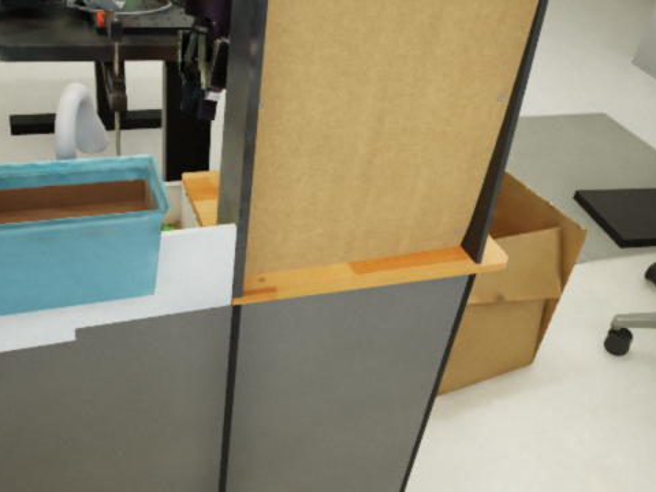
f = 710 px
(1) What's the straight distance from the gray faucet seen at column 71, row 133 over to the surface at column 599, row 397 in metres? Return JSON.
Solution: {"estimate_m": 1.33}
(2) I want to know how far the surface at column 133, row 55 is from the camera. Report lengths in metres. Return JSON.
Solution: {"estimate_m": 1.06}
(3) Give me the direct distance from the surface at column 49, row 443 to the surface at column 133, row 55. Report lengths in metres. Return JSON.
Solution: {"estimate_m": 0.56}
(4) Can you tell how far the gray faucet seen at column 71, row 133 is from the camera in metres? Return JSON.
Solution: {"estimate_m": 0.72}
